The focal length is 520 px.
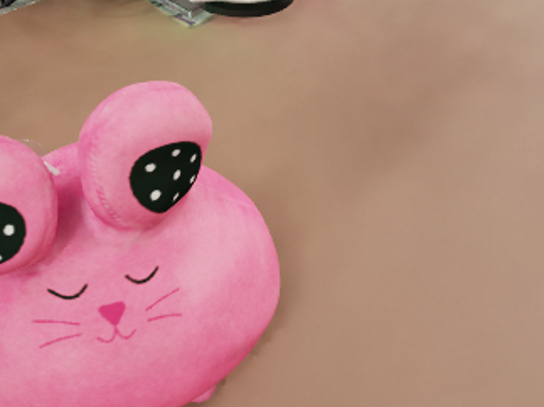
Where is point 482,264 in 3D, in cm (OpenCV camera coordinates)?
(14.9, 4.2, 41.4)

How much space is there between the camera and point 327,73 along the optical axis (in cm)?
56.7

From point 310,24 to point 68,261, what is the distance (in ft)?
1.66

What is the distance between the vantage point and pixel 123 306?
0.761 ft

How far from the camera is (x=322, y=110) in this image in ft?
1.72

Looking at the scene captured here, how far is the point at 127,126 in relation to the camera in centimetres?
18.8

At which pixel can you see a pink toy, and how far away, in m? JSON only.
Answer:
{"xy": [149, 280], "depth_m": 0.235}

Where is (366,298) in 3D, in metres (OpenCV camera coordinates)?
(0.062, 0.064, 0.385)

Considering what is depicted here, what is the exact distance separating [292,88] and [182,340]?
1.156 feet

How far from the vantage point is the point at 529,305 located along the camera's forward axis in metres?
0.40

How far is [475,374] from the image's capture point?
1.175 feet

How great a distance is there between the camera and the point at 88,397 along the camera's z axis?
0.797 feet

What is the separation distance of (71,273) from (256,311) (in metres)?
0.11

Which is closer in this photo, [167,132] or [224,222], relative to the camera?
[167,132]

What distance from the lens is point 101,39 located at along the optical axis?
0.59m

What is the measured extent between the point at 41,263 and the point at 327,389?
199mm
